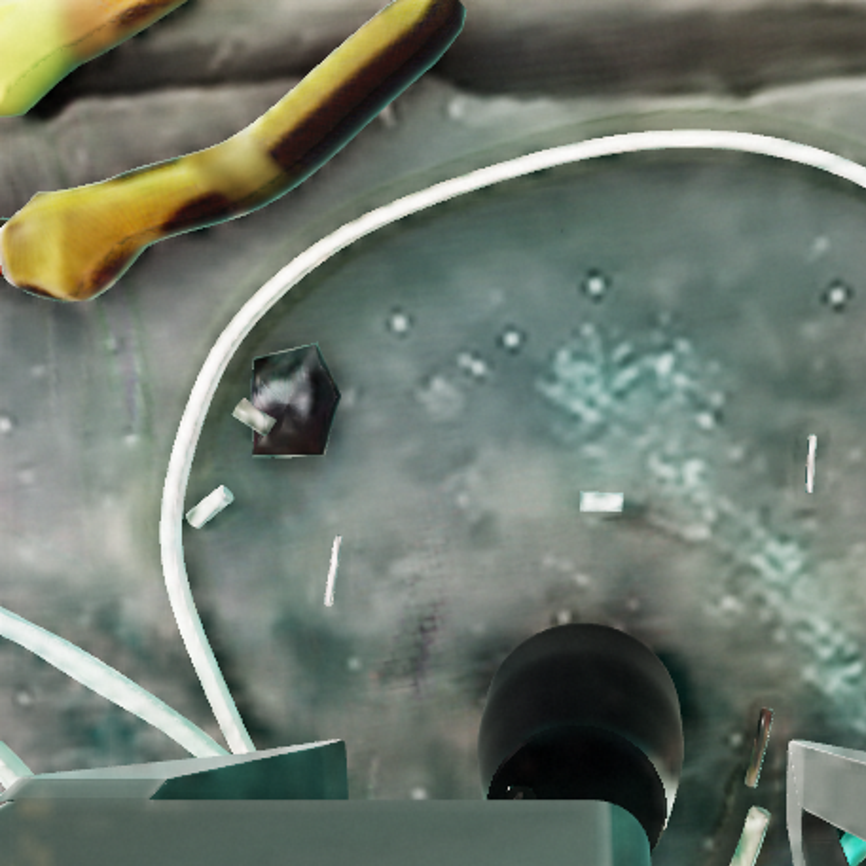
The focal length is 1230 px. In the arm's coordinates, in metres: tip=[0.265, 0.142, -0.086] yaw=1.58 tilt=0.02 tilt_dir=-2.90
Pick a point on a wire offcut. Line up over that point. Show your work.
Wire offcut: at (747, 849)
Spot straight below the gripper: (568, 768)
Error right in the picture ≈ 0.036 m
Error up in the picture ≈ -0.034 m
Picture right, in the arm's axes = (cos(yaw), sin(yaw)) = (cos(1.58), sin(1.58)) = (-0.009, 1.000)
Picture up, in the arm's axes = (-sin(yaw), cos(yaw)) = (-1.000, -0.009)
Move = error right * picture right + error up * picture up = 0.036 * (-0.009, 1.000) + (-0.034) * (-1.000, -0.009) = (0.034, 0.036) m
New position = tip + move = (0.265, 0.142) + (0.034, 0.036) = (0.299, 0.178) m
Length of the move = sqrt(0.034^2 + 0.036^2) = 0.050 m
Lined up to begin with (within 0.02 m)? 0.050 >= 0.02, so no
